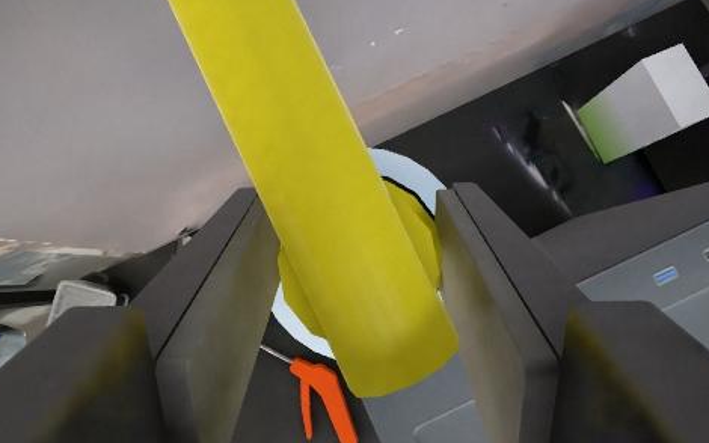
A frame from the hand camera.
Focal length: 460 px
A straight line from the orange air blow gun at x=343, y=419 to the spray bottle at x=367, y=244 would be 71.8 cm long.
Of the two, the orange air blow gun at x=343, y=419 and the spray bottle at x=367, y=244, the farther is the orange air blow gun.
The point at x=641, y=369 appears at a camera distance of 3.1 cm.
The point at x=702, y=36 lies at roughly 75.9 cm from the camera.
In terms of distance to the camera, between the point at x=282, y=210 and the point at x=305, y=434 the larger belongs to the point at x=305, y=434.
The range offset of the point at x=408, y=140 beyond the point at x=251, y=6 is 71.7 cm.
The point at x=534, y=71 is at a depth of 76.6 cm.
